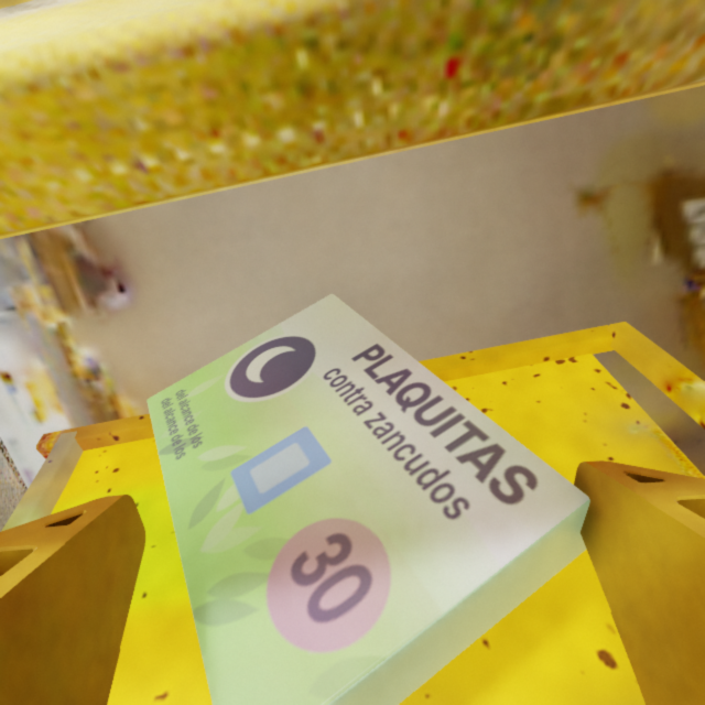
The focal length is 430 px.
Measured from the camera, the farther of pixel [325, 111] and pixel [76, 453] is pixel [76, 453].
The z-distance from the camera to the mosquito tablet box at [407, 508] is 3.8 inches.
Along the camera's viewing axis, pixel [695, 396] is 6.8 inches out.
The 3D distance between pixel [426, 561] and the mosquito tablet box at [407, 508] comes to 0.5 inches.
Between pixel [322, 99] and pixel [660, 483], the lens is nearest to pixel [322, 99].
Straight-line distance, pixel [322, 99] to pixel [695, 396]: 8.0 inches.
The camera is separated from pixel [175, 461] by 5.2 inches.
